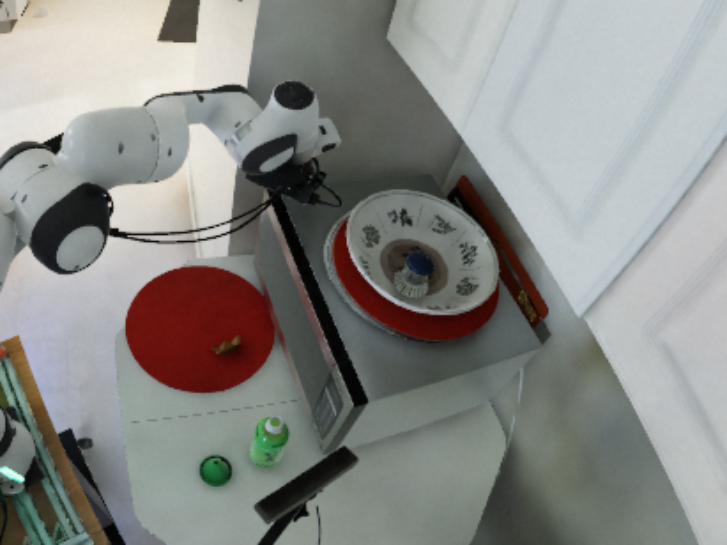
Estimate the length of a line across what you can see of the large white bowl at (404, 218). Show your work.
Real span ≈ 32.9 cm
Edge pixels: (350, 217), (495, 289)
Span in the image = √((495 − 350)² + (289 − 217)²) = 162 px
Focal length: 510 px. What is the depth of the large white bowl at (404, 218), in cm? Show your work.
Depth = focal length × real span ÷ span in the image = 510 × 32.9 ÷ 162 = 103.6 cm
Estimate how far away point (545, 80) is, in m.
0.572
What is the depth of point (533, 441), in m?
1.084
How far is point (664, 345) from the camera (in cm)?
44.1
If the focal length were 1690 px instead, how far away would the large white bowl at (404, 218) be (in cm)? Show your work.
Depth = focal length × real span ÷ span in the image = 1690 × 32.9 ÷ 162 = 343.2 cm
